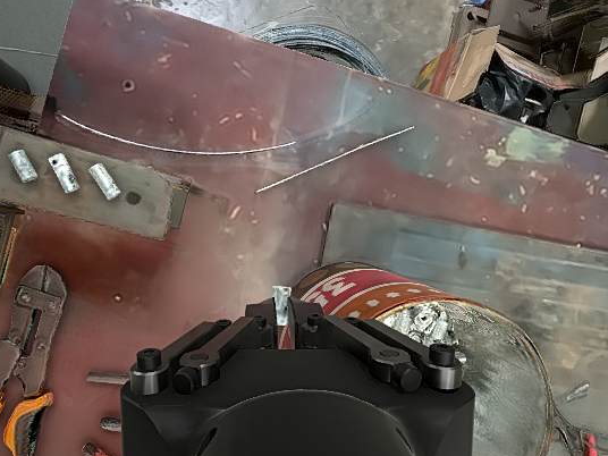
**Please identify which of pixel (558, 121) and pixel (330, 42) is nearest the camera.**
pixel (558, 121)

**depth of pixel (47, 78)**
about 87.1 cm

**Range to pixel (172, 445)?**
about 9.8 cm

**Say the depth of pixel (342, 210).**
about 41.0 cm

**At what distance from the camera does pixel (562, 433) appear?**
about 47.6 cm

